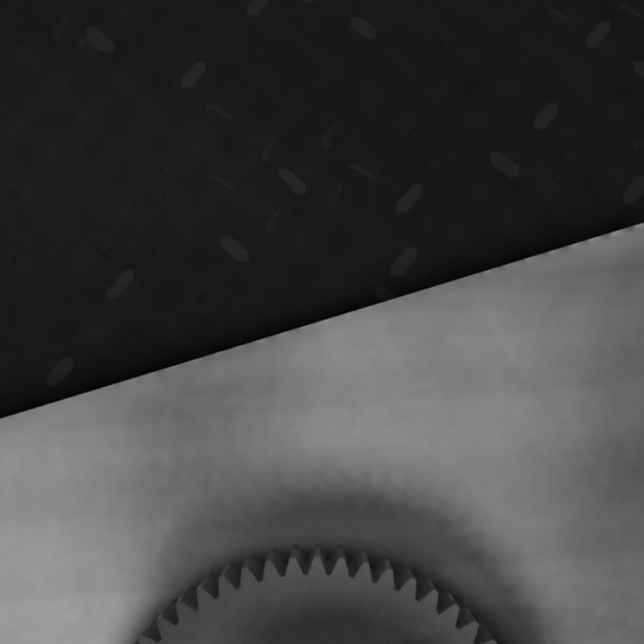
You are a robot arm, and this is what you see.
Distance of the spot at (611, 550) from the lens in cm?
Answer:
10.8 cm
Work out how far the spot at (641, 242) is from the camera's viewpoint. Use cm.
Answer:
11.4 cm
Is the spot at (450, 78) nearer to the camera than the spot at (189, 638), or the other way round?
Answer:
the spot at (189, 638)
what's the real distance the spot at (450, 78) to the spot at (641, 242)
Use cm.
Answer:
4.1 cm
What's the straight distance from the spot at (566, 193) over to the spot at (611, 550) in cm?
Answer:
5.6 cm
